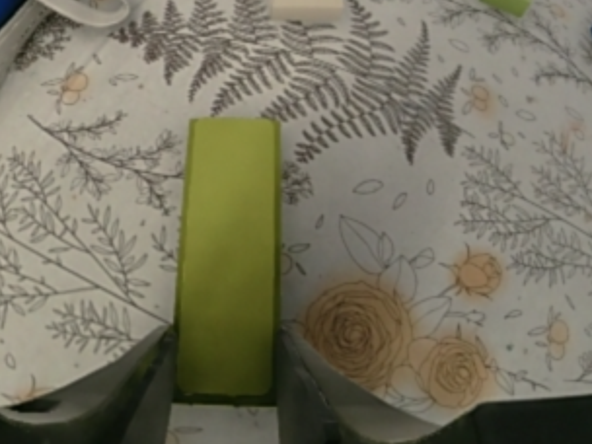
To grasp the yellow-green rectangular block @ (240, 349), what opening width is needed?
32 millimeters
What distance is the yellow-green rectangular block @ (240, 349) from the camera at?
139 millimeters
